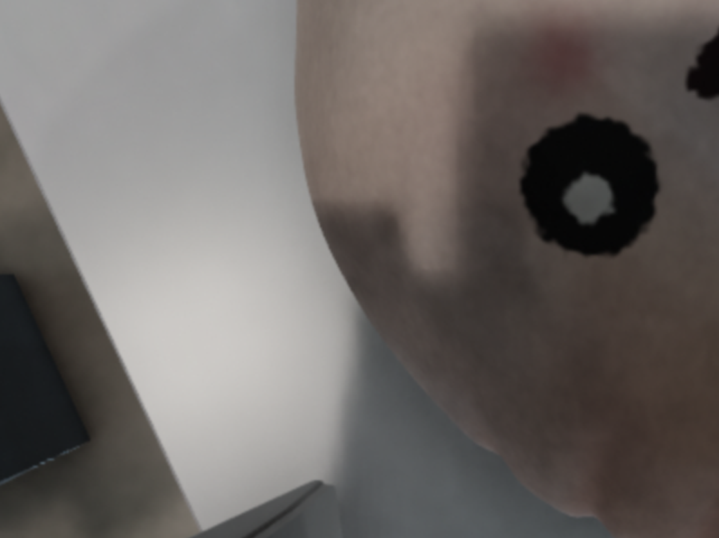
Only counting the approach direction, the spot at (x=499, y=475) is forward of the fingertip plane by 0.8 inches.
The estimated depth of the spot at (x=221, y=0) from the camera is 6.3 inches.
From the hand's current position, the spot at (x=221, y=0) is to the left.
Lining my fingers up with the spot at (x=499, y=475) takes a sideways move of 0.8 inches left.
